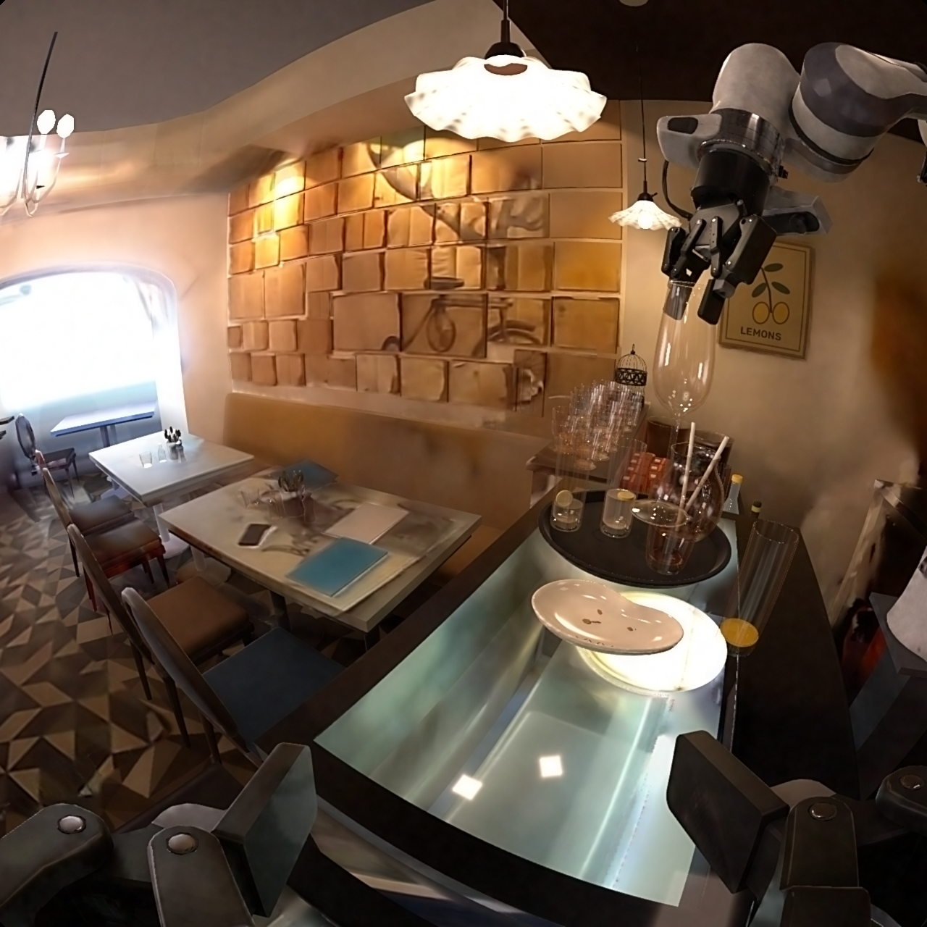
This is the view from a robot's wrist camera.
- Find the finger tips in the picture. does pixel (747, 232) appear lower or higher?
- Pixel (747, 232) is higher in the picture.
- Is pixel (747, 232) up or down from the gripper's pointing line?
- It's up.
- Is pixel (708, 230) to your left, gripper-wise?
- no
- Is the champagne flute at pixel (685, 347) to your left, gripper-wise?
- no
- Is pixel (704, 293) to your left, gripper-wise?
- no
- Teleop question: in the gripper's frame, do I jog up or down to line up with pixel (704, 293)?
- Move up.
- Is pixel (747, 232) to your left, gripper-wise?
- no
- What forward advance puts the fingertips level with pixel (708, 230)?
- 21.5cm ahead.
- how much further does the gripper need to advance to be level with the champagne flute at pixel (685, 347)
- The champagne flute at pixel (685, 347) is 24.1cm ahead.
